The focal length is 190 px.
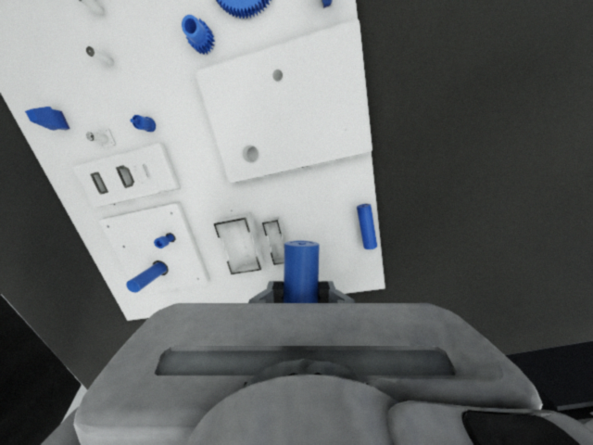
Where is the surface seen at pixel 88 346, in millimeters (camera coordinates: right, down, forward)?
(-360, 214, 334)

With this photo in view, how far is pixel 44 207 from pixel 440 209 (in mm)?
505

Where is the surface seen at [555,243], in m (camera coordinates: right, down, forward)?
(0.290, 0.023, 0.216)

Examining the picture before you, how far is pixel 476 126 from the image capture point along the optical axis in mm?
191

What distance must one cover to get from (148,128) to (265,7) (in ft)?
0.529

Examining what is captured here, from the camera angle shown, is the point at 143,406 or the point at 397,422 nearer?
the point at 397,422

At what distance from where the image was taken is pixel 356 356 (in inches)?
3.87

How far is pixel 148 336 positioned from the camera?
107 millimetres

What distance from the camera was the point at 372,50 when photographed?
180 mm

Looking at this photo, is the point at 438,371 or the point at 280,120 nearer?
the point at 438,371

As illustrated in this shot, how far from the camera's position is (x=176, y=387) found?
0.267 feet

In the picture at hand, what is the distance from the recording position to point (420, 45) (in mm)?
176

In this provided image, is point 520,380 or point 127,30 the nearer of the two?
point 520,380

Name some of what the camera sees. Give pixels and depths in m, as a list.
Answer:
- thin blue cylinder (368, 233): 0.209 m
- small blue gear (192, 31): 0.174 m
- larger blue peg (148, 274): 0.228 m
- blue stepped cylinder (151, 127): 0.206 m

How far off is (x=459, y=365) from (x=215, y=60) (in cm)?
28.9

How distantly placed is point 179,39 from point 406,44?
0.699 ft

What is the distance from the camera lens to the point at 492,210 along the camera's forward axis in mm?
212

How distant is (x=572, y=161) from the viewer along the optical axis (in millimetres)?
192
